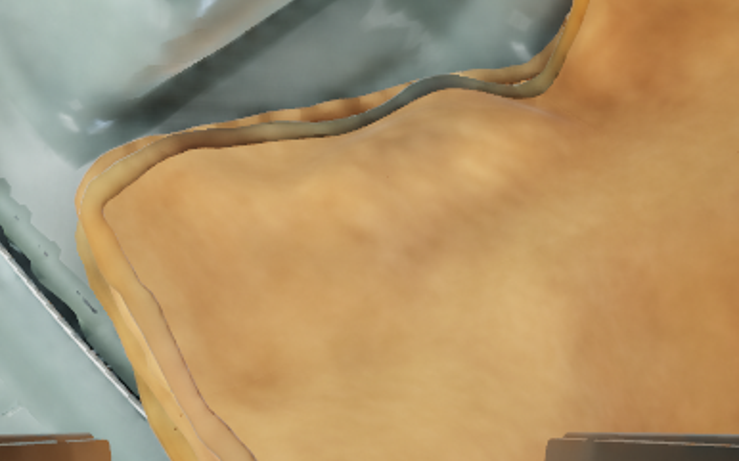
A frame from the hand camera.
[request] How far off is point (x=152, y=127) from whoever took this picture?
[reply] Around 6.9 inches
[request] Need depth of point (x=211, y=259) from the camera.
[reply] Around 6.5 inches
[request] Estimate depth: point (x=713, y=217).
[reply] Around 6.6 inches
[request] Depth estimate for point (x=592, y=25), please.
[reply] Around 7.3 inches
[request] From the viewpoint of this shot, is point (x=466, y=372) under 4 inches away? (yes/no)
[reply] No
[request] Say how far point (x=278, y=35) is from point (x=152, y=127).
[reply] Around 0.9 inches
